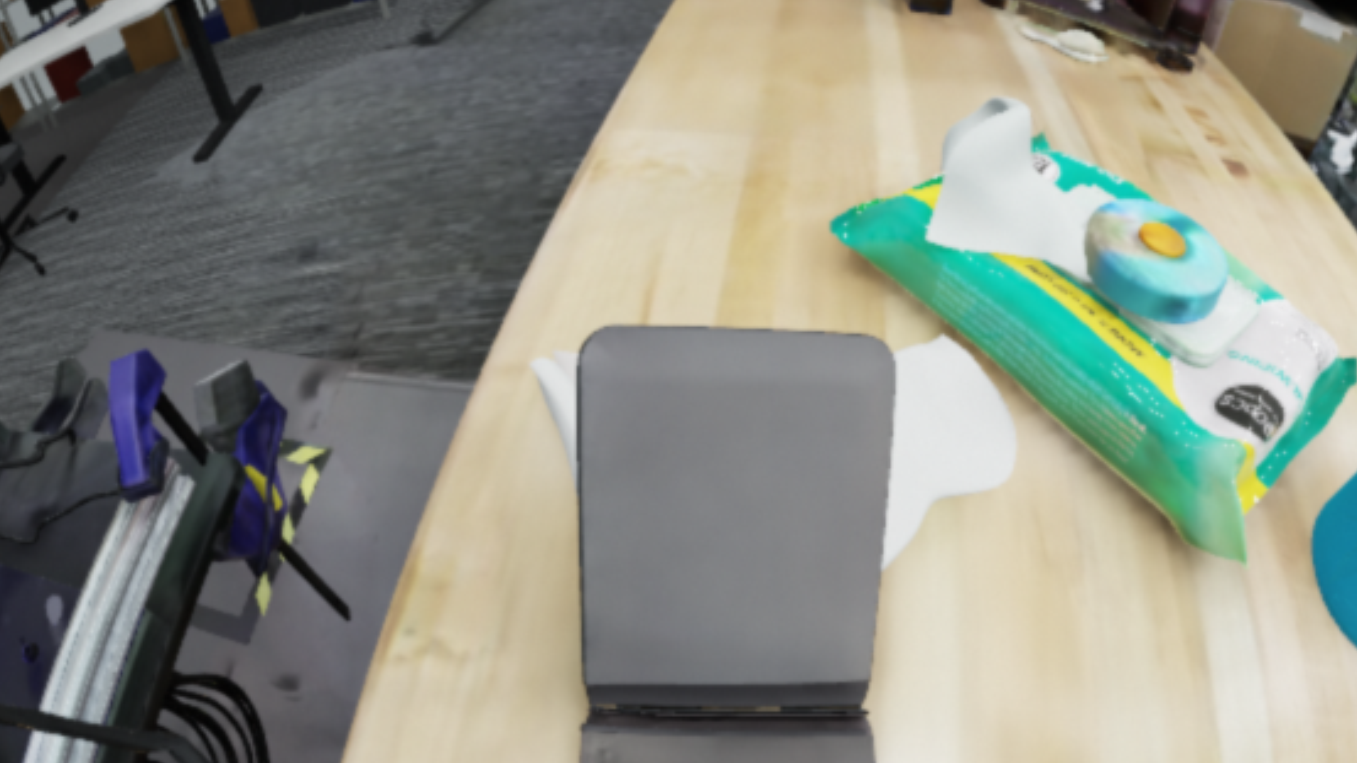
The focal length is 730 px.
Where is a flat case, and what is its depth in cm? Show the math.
Pixel: (693, 612)
Edge pixels: (582, 622), (875, 627)
Apparent size = √((875 − 582)² + (627 − 622)²) = 293 px
Physical size ≈ 9.1 cm
Distance = focal length × physical size / apparent size = 730 × 9.1 / 293 = 22.7 cm
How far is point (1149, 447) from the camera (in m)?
0.250
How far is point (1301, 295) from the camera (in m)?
0.365
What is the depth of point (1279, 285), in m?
0.369
